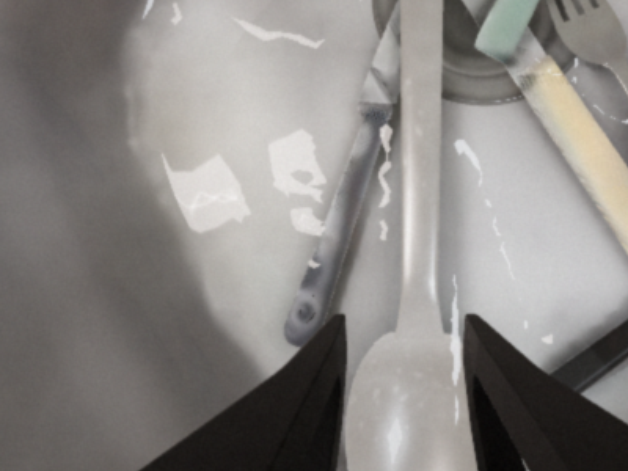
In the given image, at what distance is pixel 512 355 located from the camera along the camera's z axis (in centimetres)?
8.1

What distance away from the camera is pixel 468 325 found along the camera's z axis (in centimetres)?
10.4

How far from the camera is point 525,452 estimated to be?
0.07 metres

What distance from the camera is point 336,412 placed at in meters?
0.10

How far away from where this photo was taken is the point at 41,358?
0.15 m

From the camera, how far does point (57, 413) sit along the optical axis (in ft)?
0.47

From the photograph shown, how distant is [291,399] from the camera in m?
0.07

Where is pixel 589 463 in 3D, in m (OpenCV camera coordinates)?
(0.034, 0.027, 0.050)

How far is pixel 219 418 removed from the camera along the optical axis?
0.07m

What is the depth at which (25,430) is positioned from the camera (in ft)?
0.44
